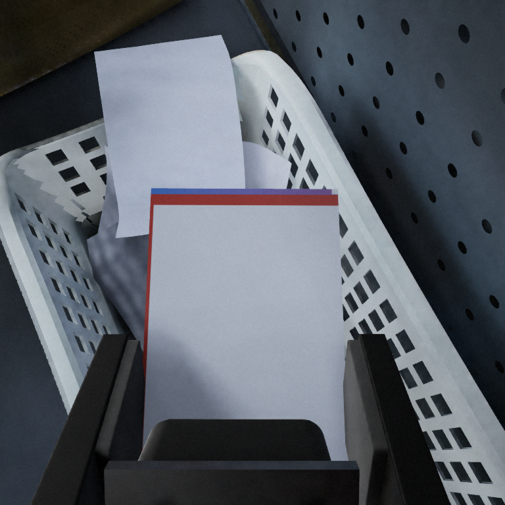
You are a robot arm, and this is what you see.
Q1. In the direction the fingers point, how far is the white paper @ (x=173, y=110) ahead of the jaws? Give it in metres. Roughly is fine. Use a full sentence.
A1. Along the tool axis, the white paper @ (x=173, y=110) sits beyond the tool tip by 0.12 m.

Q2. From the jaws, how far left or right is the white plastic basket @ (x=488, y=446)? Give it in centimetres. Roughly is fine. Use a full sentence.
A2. The side offset from the fingertips to the white plastic basket @ (x=488, y=446) works out to 8 cm to the right.

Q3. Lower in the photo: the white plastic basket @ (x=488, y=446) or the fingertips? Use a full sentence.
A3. The white plastic basket @ (x=488, y=446) is lower in the photo.

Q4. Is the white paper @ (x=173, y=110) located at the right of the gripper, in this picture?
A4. No

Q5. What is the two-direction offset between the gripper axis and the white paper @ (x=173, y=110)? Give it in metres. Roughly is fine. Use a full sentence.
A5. In the gripper frame, pointing the fingers straight at the white paper @ (x=173, y=110) calls for a shift of 0.03 m to the left and 0.04 m up.

